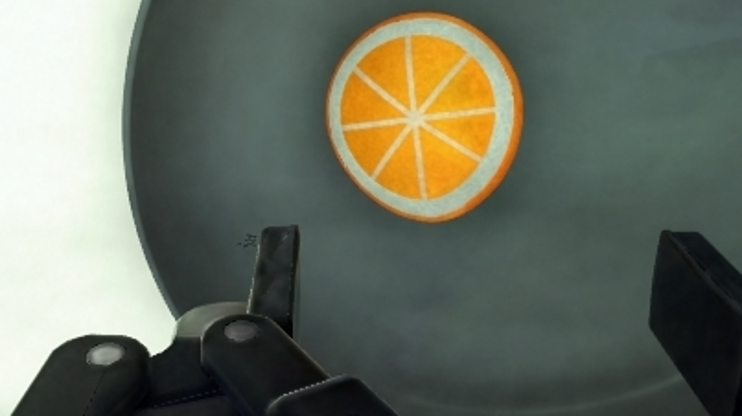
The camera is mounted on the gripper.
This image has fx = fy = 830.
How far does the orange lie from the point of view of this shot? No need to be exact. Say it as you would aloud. twenty-two centimetres
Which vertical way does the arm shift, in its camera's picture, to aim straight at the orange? up
